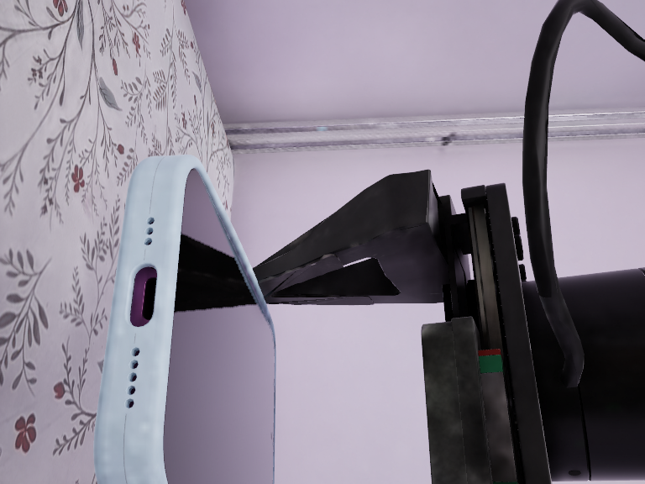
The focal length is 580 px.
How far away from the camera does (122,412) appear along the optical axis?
0.325 ft

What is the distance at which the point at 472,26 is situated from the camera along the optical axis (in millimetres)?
635

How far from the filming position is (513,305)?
15.0 cm

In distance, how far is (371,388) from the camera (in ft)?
2.012

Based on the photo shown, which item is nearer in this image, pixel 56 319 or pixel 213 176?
pixel 56 319

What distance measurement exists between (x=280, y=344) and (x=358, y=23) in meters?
0.361

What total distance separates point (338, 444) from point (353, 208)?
1.507ft

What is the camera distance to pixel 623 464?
0.144 metres

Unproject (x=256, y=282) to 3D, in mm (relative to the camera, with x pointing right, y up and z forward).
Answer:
(-23, -14, 200)

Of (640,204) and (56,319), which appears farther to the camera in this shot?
(640,204)

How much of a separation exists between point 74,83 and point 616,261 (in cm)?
60.0

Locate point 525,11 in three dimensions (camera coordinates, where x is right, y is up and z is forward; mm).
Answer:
(216, 245, 619)

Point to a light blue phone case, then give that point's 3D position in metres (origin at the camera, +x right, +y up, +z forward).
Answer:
(124, 454), at (-0.033, -0.035, 0.097)

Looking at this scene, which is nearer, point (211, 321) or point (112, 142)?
point (211, 321)

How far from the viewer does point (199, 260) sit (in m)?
0.131

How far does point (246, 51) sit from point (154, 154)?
28.5 centimetres

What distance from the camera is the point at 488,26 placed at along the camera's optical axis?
63.6 cm

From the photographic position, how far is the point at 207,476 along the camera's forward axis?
0.428 ft
